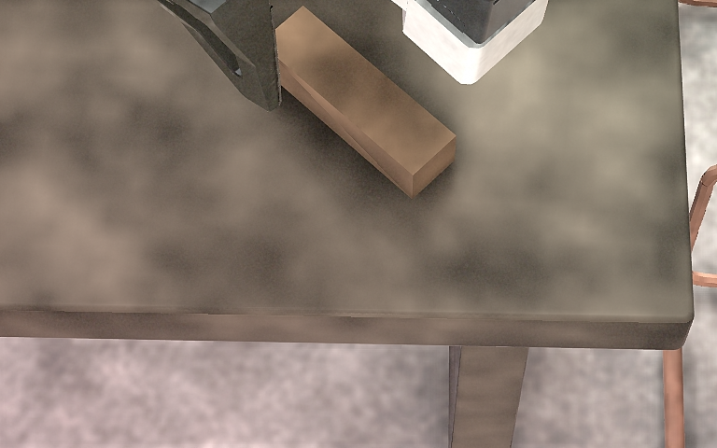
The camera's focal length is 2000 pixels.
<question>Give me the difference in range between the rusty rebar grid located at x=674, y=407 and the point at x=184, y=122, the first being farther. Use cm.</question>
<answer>roughly 15.3cm</answer>
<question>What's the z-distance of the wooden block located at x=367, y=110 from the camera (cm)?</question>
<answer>roughly 64.5cm</answer>
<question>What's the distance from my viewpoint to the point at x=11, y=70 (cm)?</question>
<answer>roughly 67.3cm</answer>
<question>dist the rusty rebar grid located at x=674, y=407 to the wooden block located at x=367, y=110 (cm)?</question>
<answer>roughly 24.0cm</answer>
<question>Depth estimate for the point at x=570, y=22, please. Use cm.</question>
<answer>roughly 67.9cm</answer>
